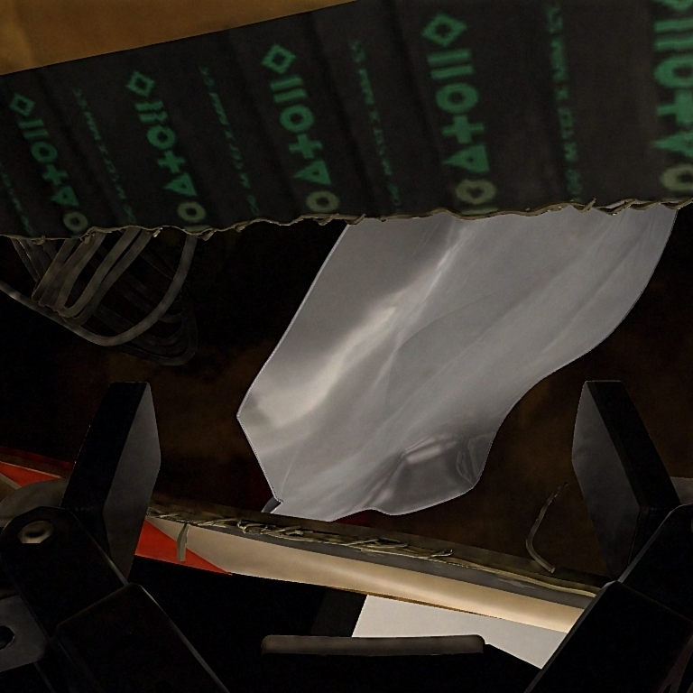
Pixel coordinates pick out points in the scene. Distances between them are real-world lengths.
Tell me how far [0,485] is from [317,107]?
193mm

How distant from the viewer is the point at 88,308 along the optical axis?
0.278 meters

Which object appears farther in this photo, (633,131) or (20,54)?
(20,54)

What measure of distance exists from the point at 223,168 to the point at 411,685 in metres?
0.099

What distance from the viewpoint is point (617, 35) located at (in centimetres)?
11.1

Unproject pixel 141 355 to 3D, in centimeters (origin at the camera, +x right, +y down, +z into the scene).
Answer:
(-8.0, 0.4, 31.6)

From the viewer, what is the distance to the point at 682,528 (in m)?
0.121

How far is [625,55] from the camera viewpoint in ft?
0.369

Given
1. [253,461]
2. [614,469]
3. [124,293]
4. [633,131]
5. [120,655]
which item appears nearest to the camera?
[120,655]

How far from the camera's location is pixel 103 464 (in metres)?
0.138

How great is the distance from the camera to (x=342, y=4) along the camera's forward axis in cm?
12.6

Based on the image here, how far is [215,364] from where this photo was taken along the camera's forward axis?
1.275ft

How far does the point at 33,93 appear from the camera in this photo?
0.540 feet

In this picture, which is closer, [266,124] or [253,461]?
[266,124]

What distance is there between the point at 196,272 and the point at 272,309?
0.099 m

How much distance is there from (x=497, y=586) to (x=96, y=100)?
0.418 ft

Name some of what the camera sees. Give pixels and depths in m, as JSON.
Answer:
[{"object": "grey coil", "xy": [45, 293], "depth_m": 0.286}]

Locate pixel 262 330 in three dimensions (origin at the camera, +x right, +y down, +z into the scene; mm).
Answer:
(-41, -8, 395)
